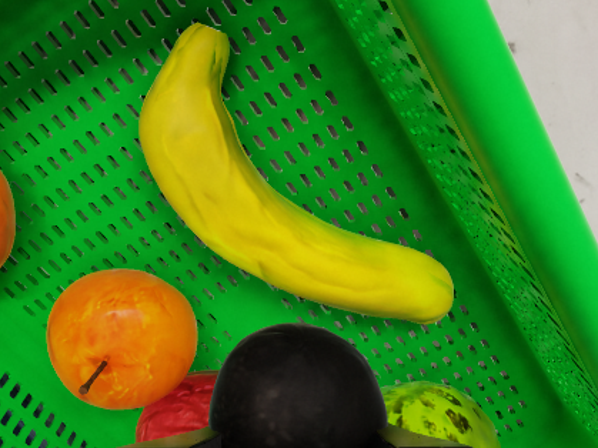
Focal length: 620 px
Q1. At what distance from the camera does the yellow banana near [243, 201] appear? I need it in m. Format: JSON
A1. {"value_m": 0.216}

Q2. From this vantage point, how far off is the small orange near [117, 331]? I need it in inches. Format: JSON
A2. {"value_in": 9.5}

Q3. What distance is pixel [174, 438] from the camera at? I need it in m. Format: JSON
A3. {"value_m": 0.162}

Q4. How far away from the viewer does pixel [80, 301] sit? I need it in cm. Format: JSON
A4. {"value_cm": 24.5}

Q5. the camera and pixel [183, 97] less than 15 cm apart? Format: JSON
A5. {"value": false}

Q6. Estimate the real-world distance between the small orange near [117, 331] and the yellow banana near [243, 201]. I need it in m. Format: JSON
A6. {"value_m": 0.075}

